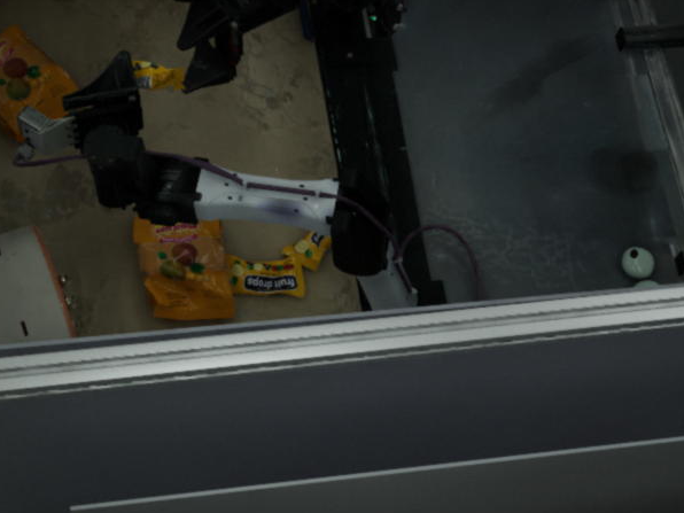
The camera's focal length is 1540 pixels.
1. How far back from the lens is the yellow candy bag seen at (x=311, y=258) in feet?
Approx. 7.7 feet
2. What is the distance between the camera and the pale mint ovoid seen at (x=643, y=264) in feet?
Approx. 7.9 feet
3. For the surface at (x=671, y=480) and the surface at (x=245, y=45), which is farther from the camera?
The surface at (x=245, y=45)
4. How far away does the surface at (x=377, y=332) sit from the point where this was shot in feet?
Approx. 4.3 feet
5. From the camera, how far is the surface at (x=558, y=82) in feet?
Approx. 8.4 feet
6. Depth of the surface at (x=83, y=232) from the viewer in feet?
Approx. 7.7 feet
